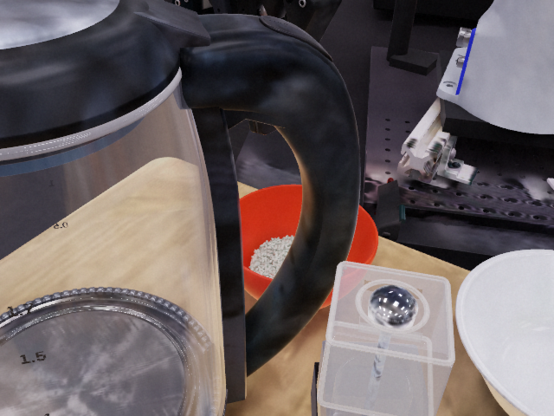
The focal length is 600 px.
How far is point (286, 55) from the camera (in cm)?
22.2
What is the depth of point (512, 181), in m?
0.69
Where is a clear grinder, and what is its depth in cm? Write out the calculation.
Pixel: (374, 353)
Endpoints: (325, 337), (455, 358)
Span in pixels = sqrt((455 - 325)^2 + (358 - 337)^2) = 132 px
Actual span: about 4.4 cm
Distance = focal length * actual span / span in pixels = 600 * 4.4 / 132 = 20.0 cm
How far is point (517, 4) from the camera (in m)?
0.60
